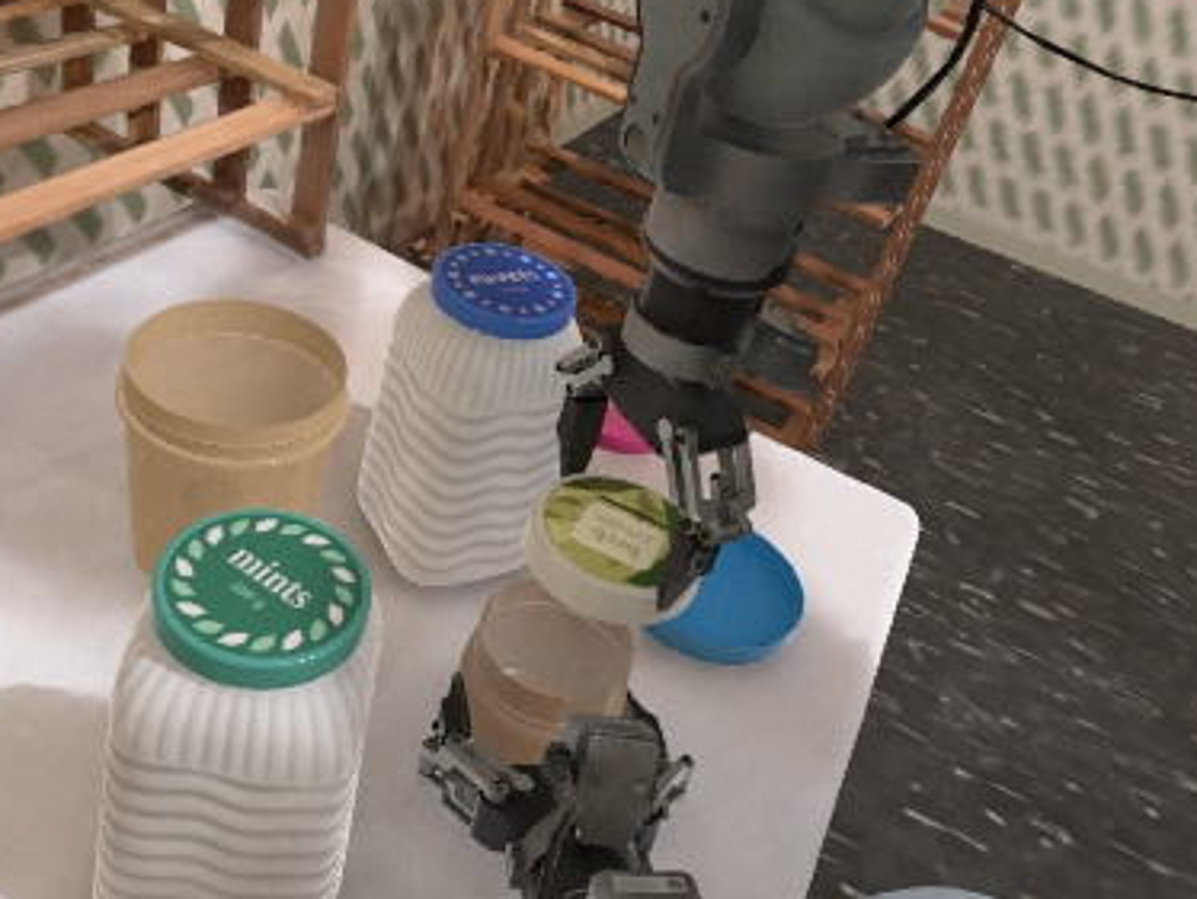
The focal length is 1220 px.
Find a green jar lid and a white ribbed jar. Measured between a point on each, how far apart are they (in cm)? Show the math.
Green jar lid: at (264, 567), depth ~ 49.9 cm
White ribbed jar: at (241, 814), depth ~ 49.6 cm
Difference in the image plane ~ 10.0 cm
Depth difference = 49.9 - 49.6 = 0.3 cm
Total distance = sqrt(difference in the image plane**2 + depth difference**2) = sqrt(10.0**2 + 0.3**2) = 10.0 cm
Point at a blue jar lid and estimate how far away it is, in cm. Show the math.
Pixel: (532, 286)
Edges: (432, 274), (572, 309)
Apparent size = sqrt((572 - 432)**2 + (309 - 274)**2) = 144 px
Physical size ~ 8.4 cm
Distance = focal length * physical size / apparent size = 1220 * 8.4 / 144 = 71.2 cm
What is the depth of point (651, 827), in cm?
59.3
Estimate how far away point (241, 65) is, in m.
1.004
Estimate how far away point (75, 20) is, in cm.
112.7
